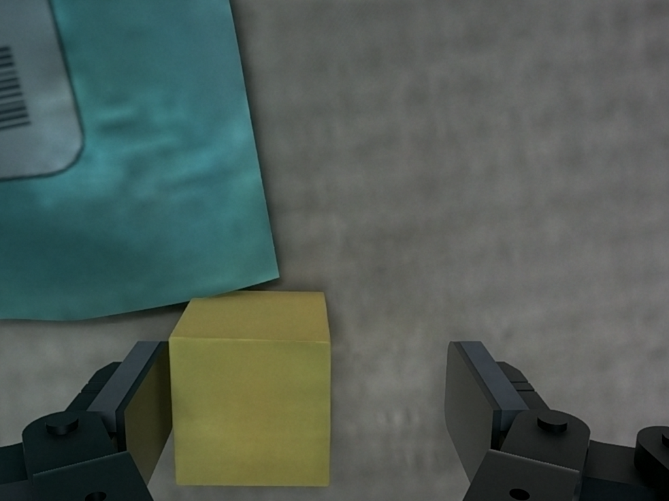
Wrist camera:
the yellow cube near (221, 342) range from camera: 0.14 m
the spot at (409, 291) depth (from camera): 0.17 m
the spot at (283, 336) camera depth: 0.14 m
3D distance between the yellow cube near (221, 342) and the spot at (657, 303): 0.12 m
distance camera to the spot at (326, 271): 0.17 m
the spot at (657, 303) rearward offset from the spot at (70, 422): 0.07 m
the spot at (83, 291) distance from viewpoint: 0.16 m
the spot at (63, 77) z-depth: 0.14 m
